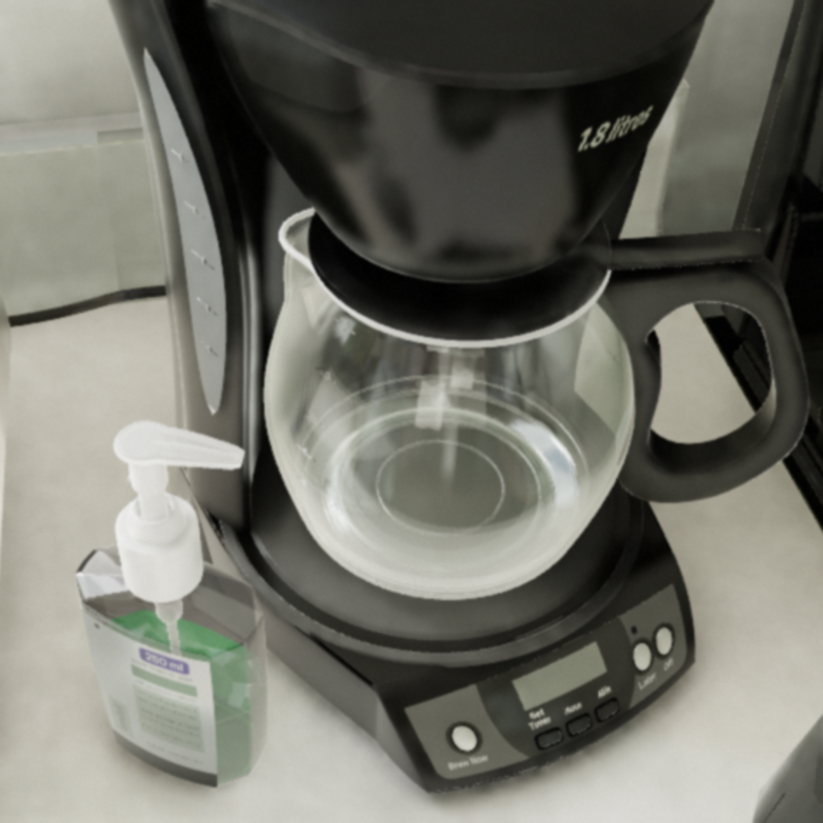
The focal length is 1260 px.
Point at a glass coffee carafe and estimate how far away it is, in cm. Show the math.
Location: (403, 459)
Opposite edges: (264, 392), (794, 447)
Span in the image = sqrt((794 - 264)**2 + (447 - 392)**2) = 533 px
Physical span ~ 21.0 cm
Distance = focal length * physical span / span in the image = 1260 * 21.0 / 533 = 49.6 cm
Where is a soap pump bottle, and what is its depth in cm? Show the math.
Location: (152, 659)
Opposite edges: (83, 615), (255, 595)
Span in the image = sqrt((255 - 83)**2 + (615 - 595)**2) = 173 px
Physical span ~ 6.4 cm
Distance = focal length * physical span / span in the image = 1260 * 6.4 / 173 = 46.6 cm
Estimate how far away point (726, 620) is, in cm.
56.8
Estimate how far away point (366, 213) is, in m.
0.40
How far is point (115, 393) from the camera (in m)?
0.68
